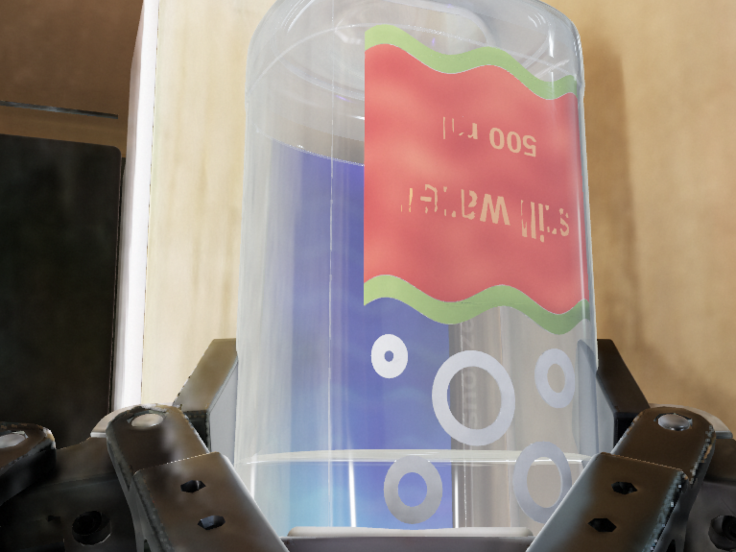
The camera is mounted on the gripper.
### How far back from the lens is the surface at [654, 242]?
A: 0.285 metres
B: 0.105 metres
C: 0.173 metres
C

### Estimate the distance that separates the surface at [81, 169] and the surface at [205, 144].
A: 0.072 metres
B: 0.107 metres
B

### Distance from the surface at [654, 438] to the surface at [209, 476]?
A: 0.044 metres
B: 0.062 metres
B

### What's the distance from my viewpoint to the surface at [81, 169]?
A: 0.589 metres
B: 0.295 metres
B

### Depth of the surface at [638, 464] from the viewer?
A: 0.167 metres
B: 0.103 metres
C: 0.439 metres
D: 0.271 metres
B

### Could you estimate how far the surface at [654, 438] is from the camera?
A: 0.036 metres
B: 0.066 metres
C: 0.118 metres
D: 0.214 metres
C

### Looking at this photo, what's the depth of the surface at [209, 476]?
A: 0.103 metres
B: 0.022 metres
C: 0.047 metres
A

